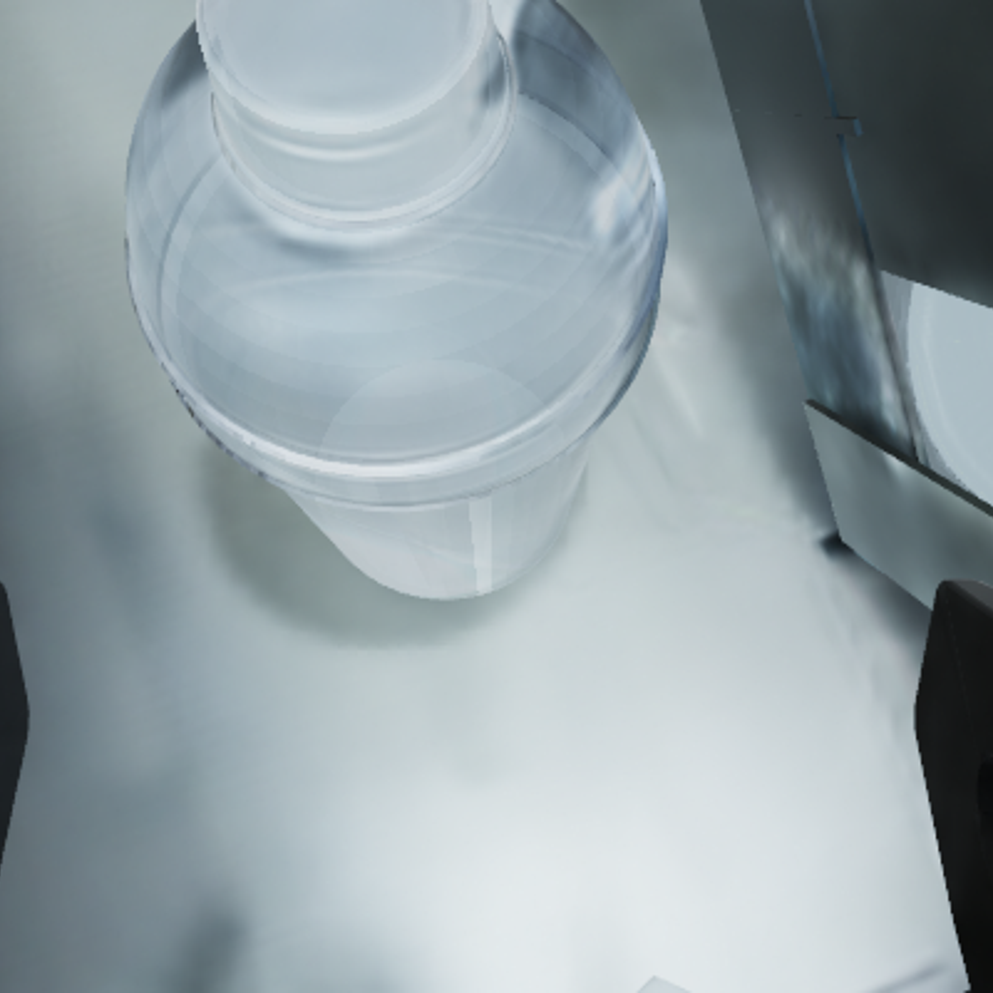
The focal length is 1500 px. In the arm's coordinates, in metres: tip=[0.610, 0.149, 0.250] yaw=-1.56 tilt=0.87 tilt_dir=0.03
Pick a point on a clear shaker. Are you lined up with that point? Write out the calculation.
Clear shaker: at (450, 343)
Where the gripper would land, going straight down: (507, 895)
Gap right in the picture ≈ -0.006 m
Gap up in the picture ≈ 0.066 m
Picture right, in the arm's axes = (cos(yaw), sin(yaw)) = (cos(-1.56), sin(-1.56)) = (0.011, -1.000)
Picture up, in the arm's axes = (-sin(yaw), cos(yaw)) = (1.000, 0.011)
Move = gap right · picture right + gap up · picture up = -0.006 · (0.011, -1.000) + 0.066 · (1.000, 0.011) = (0.066, 0.007) m
New position = tip + move = (0.610, 0.149) + (0.066, 0.007) = (0.676, 0.156) m
Length of the move = √(0.066² + 0.007²) = 0.066 m
Lined up (within 0.02 m)? 0.066 ≥ 0.02, so no
